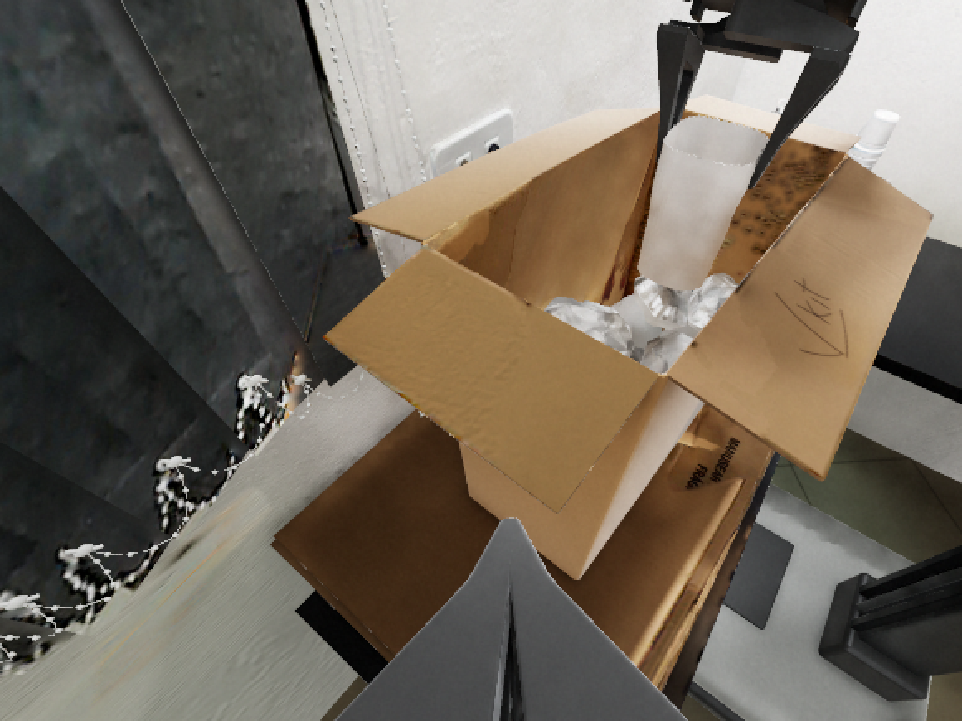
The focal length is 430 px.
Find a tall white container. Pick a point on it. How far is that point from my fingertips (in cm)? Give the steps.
Where the fingertips would meet: pixel (510, 539), depth ≈ 11.4 cm
Tall white container: pixel (672, 254), depth ≈ 34.6 cm
Ahead = object depth - fingertip depth = 34.6 - 11.4 = 23.2 cm
Right of the fingertips ≈ 11.8 cm
Down from the fingertips ≈ -15.5 cm
Total distance = √(ahead² + right² + down²) = √(23.2² + 11.8² + (-15.5)²) = 30.3 cm
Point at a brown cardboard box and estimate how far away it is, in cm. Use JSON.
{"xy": [516, 393], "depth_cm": 19.3}
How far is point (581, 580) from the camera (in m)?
0.448
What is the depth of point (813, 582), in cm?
86.2
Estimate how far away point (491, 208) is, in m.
0.272
